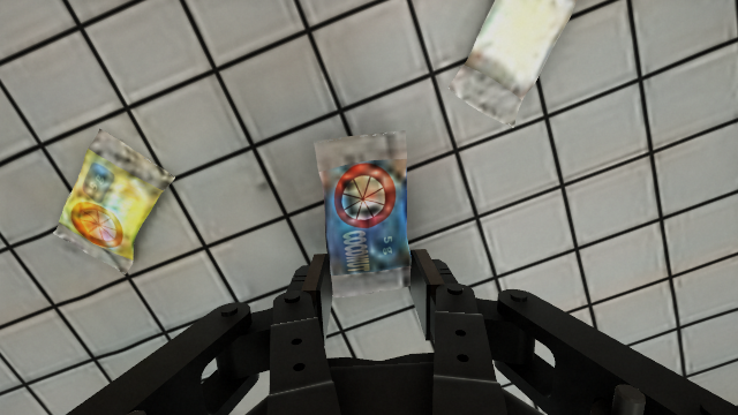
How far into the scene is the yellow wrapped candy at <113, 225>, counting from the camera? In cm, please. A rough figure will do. Approximately 17 cm
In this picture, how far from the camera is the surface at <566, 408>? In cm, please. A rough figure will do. Approximately 9 cm
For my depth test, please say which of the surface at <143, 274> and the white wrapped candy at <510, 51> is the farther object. The surface at <143, 274>
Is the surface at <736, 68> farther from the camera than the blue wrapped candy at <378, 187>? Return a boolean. True
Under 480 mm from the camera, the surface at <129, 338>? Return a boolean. True
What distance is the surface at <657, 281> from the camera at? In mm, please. Approximately 200 mm
